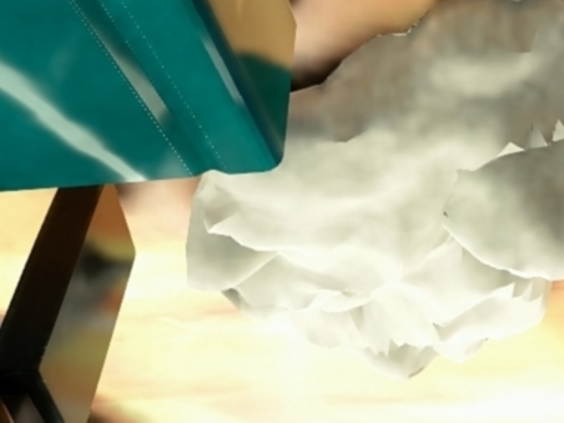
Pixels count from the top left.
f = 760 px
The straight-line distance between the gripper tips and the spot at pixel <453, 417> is 5.9 inches.
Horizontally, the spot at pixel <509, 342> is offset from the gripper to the right.
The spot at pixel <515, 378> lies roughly 4.4 inches from the fingertips.
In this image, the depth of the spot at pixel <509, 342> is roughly 7.7 inches.
